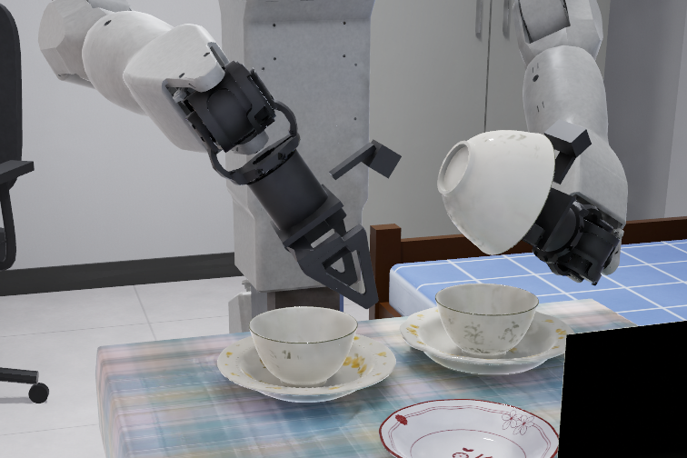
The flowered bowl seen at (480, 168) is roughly 0.112 m across.
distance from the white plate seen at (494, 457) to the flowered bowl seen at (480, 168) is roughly 0.300 m
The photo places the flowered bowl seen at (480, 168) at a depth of 1.045 m.
